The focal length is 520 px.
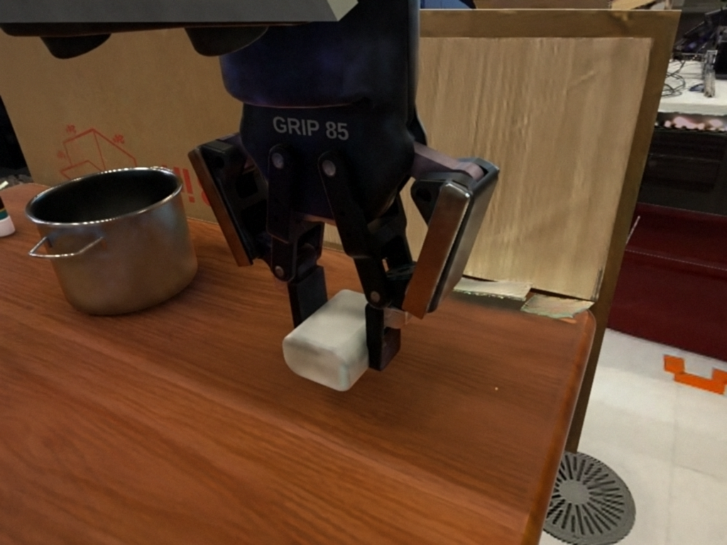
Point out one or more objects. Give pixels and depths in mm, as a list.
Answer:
- silver pot (100, 217): 390 mm
- white charger (321, 339): 237 mm

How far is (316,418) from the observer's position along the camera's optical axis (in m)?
0.26

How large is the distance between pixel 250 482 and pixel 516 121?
23.7cm

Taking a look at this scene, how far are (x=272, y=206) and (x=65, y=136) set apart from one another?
0.41 meters

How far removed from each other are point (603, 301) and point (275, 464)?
0.731ft

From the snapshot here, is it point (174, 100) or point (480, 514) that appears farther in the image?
point (174, 100)

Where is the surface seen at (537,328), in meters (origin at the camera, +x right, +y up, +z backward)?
(0.103, -0.033, -0.309)

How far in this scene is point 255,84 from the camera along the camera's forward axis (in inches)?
6.80

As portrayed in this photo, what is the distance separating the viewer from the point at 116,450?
24.3 cm

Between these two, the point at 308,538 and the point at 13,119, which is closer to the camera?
the point at 308,538

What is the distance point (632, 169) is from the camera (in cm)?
28.4

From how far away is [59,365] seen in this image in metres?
0.30

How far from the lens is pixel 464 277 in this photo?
363 millimetres

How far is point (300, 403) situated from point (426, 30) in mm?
220

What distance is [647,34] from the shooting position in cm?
25.0

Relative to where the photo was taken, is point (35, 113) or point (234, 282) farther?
point (35, 113)

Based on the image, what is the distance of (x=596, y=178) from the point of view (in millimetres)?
294

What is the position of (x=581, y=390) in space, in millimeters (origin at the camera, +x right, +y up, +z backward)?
(153, -83, -366)
